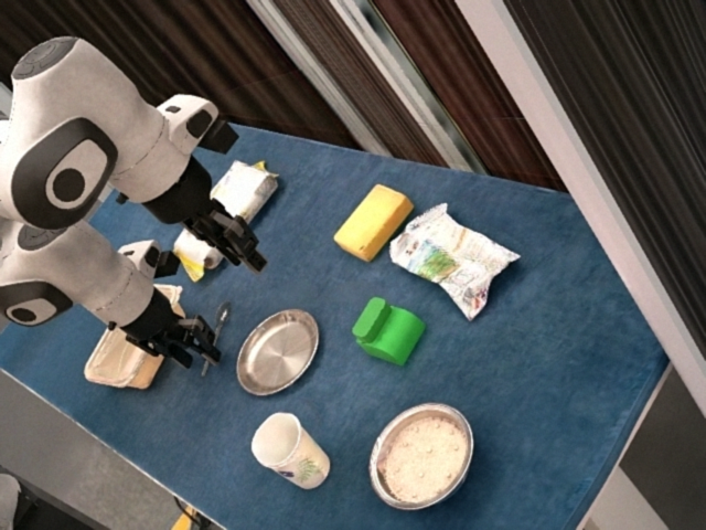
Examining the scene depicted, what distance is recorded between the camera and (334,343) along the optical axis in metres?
1.417

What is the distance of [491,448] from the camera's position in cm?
118.7

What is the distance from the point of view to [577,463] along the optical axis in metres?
1.119

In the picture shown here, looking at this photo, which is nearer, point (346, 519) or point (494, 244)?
point (346, 519)

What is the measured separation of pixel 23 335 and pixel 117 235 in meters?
0.243

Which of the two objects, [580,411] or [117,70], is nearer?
[117,70]

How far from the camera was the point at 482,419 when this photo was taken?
1.217m

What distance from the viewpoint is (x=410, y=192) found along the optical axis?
1.513m

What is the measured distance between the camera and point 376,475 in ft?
3.927

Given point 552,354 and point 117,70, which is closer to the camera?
point 117,70

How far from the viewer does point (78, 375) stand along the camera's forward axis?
1.683 m

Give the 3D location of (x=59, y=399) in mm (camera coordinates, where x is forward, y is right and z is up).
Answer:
(1676, -480, -219)

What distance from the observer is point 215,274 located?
1.647 metres

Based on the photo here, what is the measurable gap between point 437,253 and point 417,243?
4.1 cm

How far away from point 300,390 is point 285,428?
4.47 inches

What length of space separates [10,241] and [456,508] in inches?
27.09

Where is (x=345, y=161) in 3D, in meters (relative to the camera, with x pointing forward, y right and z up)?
(1.637, -0.011, 0.165)
